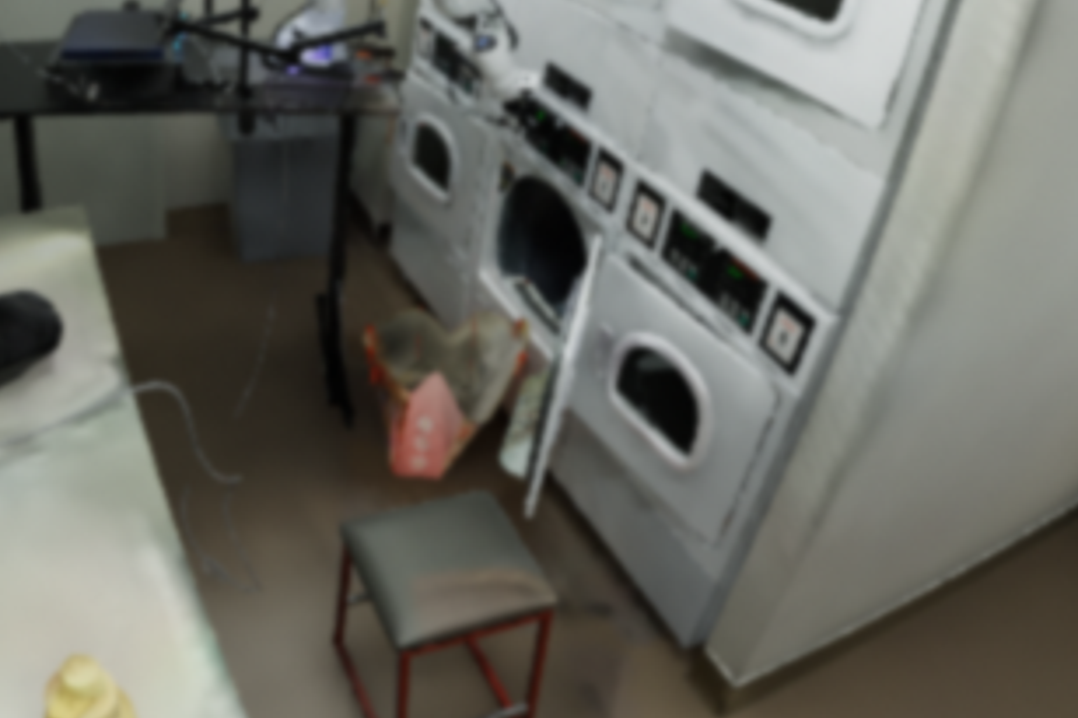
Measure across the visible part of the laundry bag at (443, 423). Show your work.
Physical size: about 43.5 cm
Endpoints: (441, 472), (448, 333)
Apparent size = sqrt((448 - 441)^2 + (472 - 333)^2) = 139 px
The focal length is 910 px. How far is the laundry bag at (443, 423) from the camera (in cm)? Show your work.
Distance = focal length * physical size / apparent size = 910 * 43.5 / 139 = 284.8 cm
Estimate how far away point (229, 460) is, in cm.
262.5
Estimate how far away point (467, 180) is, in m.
2.88
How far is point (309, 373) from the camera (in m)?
3.04
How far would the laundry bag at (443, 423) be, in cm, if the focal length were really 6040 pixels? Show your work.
Distance = focal length * physical size / apparent size = 6040 * 43.5 / 139 = 1890.2 cm
